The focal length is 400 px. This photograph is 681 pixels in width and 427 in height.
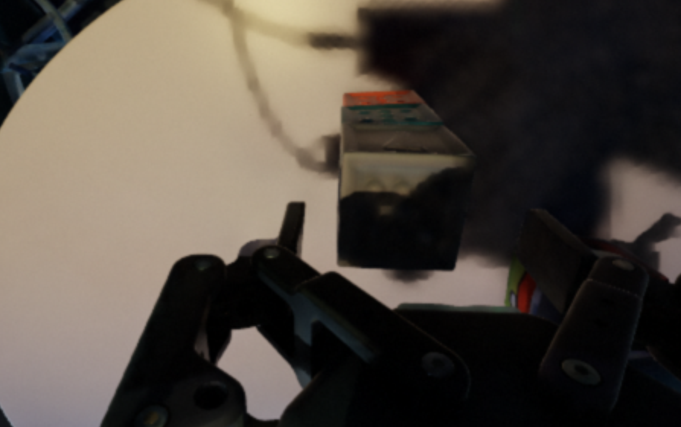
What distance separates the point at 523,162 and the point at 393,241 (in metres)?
0.21

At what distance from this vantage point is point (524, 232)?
15.8cm

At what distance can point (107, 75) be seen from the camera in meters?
0.30

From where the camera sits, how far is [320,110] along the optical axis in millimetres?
312

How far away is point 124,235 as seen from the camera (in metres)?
0.36

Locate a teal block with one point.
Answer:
(349,116)

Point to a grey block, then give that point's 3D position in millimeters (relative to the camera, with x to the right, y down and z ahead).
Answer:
(401, 223), at (26, 4, 175)

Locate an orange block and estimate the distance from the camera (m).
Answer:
[406, 98], 0.285 m

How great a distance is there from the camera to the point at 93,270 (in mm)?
377

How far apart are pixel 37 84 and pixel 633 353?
443mm

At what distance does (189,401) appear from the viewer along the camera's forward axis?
6.8 centimetres

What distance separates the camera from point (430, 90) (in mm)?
307

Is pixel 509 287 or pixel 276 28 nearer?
pixel 276 28

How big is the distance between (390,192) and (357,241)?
27 millimetres

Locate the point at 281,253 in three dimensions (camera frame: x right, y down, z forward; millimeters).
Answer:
(-17, 11, 112)

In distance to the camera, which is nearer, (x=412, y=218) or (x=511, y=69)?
(x=412, y=218)

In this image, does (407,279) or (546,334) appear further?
(407,279)

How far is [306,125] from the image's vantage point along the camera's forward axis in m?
0.32

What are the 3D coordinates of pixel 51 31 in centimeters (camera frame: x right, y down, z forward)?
(-85.3, -53.5, 110.9)

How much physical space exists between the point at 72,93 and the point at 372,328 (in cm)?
33.4
